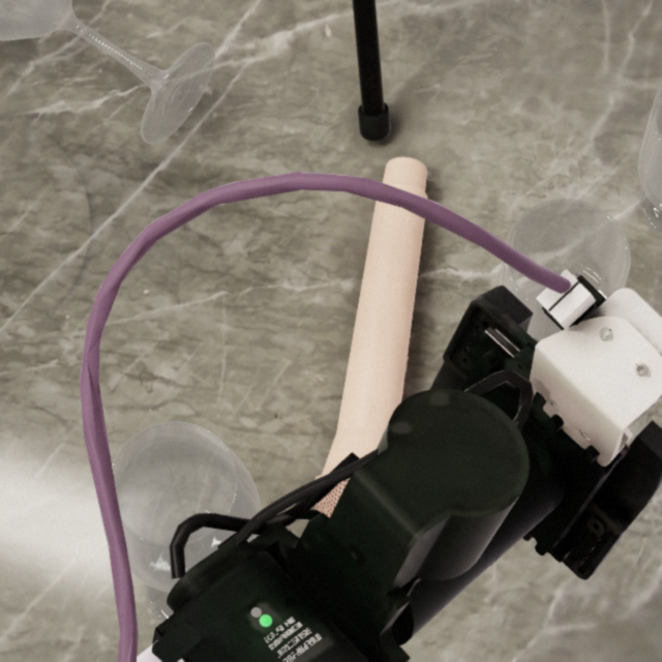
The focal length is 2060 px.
Operator: What is the Euclidean distance between the clear wine glass located at <43, 16> and the spot at <356, 588>?
Robot: 0.53 m
Operator: If you stretched a string from the spot at <30, 489> straight to the black music stand located at <369, 129>, how long would it be?
Robot: 0.29 m
Operator: I'd like to know the distance between the spot at <262, 485> and the spot at <326, 162>.
Robot: 0.21 m
Operator: What's the distance to the clear wine glass located at <43, 16> from the camera position?
Robot: 1.23 m
Operator: how far apart the spot at <338, 153> and the spot at <32, 328>
Robot: 0.21 m
Operator: Give the depth of the spot at <32, 328> relative to the camera.
Robot: 1.21 m
Operator: Which one is closer up, the black music stand located at <369, 129> or the spot at <356, 588>?
Robot: The spot at <356, 588>
